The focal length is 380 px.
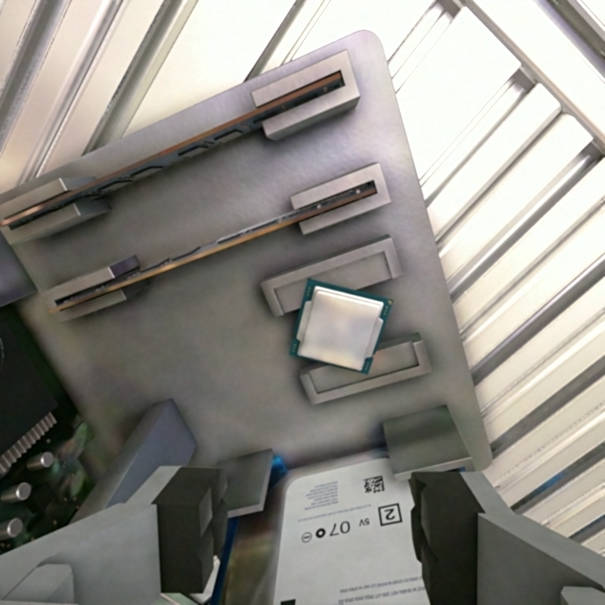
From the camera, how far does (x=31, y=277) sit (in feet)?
0.588

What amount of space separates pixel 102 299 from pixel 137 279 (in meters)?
0.025

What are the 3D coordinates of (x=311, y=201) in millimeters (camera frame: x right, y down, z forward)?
(3, -36, 136)

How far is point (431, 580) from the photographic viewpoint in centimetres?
6.8

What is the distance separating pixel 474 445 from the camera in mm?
192

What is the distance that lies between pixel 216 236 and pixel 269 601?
144 millimetres

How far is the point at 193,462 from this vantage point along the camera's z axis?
21.0 cm

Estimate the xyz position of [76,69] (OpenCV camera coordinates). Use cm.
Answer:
(-9.2, -9.5, 15.5)

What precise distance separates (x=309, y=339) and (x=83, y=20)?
0.510ft

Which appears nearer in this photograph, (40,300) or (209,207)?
(209,207)

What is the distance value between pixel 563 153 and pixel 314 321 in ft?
0.397

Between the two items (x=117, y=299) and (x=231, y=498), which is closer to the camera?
(x=117, y=299)

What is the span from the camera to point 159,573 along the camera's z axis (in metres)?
0.072

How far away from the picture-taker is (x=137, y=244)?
0.557ft

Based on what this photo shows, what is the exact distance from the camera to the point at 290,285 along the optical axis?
0.537ft

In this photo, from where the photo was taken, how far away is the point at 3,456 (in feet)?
0.490

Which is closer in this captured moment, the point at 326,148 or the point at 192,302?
the point at 326,148

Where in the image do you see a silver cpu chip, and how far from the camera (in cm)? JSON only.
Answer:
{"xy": [327, 320], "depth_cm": 16.3}

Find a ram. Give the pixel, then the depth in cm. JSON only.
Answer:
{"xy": [262, 229], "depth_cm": 13.5}
